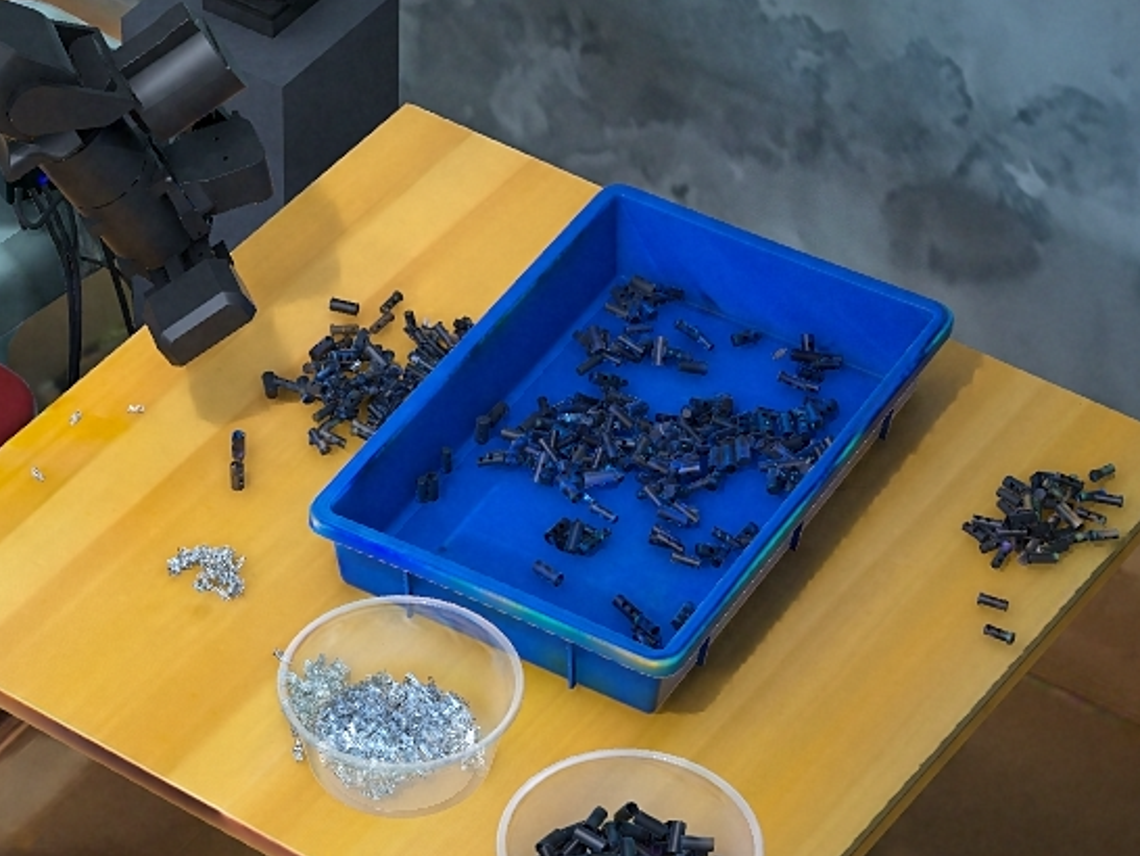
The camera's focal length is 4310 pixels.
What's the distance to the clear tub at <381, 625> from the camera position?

~2.49 m

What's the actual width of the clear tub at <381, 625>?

~0.13 m

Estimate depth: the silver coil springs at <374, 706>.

~2.48 m

